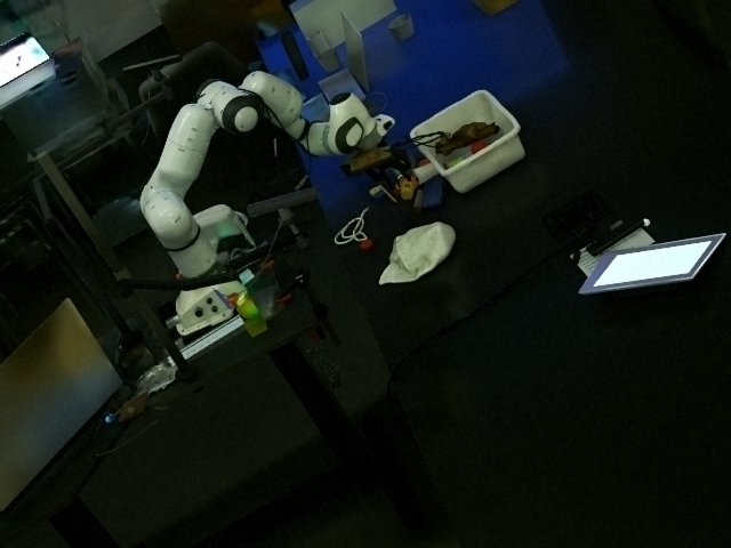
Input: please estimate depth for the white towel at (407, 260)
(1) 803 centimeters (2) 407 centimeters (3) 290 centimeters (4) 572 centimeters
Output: (2)
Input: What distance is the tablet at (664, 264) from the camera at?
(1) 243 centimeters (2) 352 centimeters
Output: (2)
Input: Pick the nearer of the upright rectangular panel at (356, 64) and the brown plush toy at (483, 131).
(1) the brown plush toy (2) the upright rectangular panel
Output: (1)
